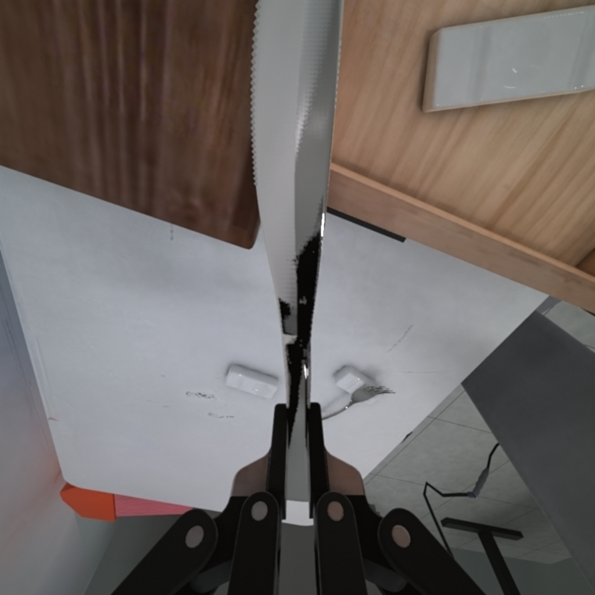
Seen from the camera, the spot at (132, 56) lies at a depth of 86 mm.
From the white block located at (538, 45) to the spot at (132, 56) it is 212 mm.
Seen from the camera, the white block located at (538, 45) lies at a depth of 147 mm.
Measured from the camera, the farther of the spot at (455, 64) and the silver knife located at (301, 161) is the spot at (455, 64).
From the camera's viewpoint, the closer of the spot at (261, 462) and the spot at (529, 422) is the spot at (261, 462).
For the spot at (518, 454) versus the spot at (322, 231), closer to the camera is the spot at (322, 231).
